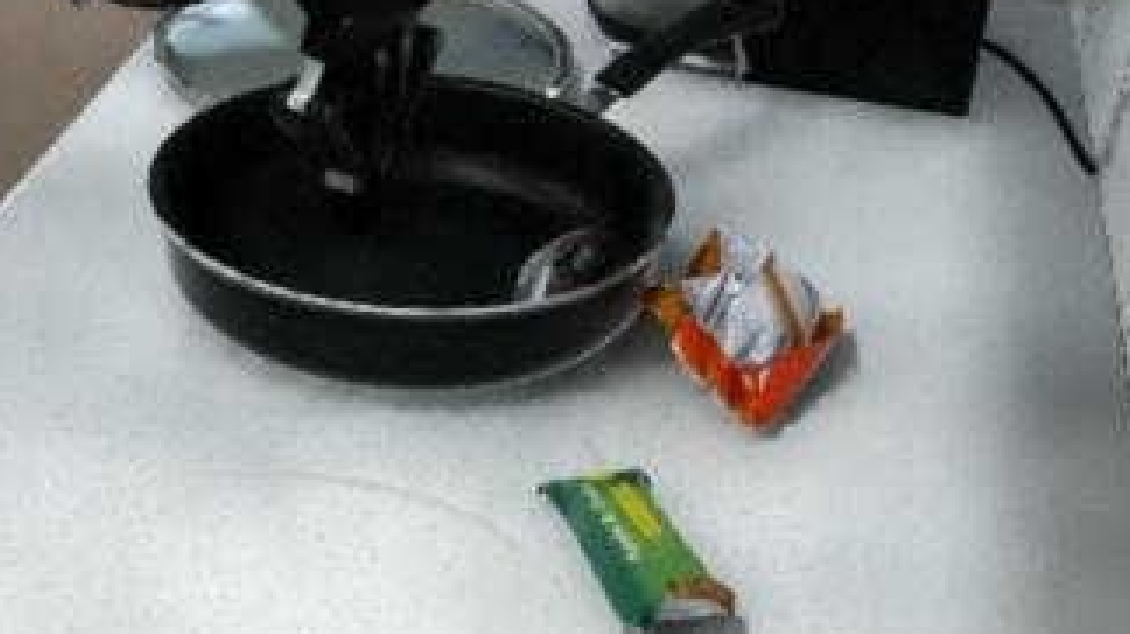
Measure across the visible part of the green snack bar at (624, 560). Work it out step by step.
Physical size ≈ 4.0 cm
Edge pixels: (598, 580), (671, 525)
Size in the image = sqrt((671 - 598)^2 + (580 - 525)^2) = 91 px
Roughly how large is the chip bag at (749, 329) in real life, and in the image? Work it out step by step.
Physical size ≈ 7.8 cm
Edge pixels: (689, 273), (804, 380)
Size in the image = sqrt((804 - 689)^2 + (380 - 273)^2) = 157 px
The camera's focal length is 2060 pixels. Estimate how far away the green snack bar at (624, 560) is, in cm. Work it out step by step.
Depth = focal length * physical size / size in the image = 2060 * 4.0 / 91 = 90.5 cm
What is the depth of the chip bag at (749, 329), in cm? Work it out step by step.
Depth = focal length * physical size / size in the image = 2060 * 7.8 / 157 = 102.3 cm
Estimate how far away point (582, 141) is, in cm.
118.1
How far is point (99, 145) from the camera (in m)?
1.235
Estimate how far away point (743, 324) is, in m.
1.019
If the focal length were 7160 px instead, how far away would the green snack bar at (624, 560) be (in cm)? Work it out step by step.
Depth = focal length * physical size / size in the image = 7160 * 4.0 / 91 = 314.7 cm
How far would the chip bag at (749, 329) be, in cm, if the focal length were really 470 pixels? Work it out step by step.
Depth = focal length * physical size / size in the image = 470 * 7.8 / 157 = 23.4 cm
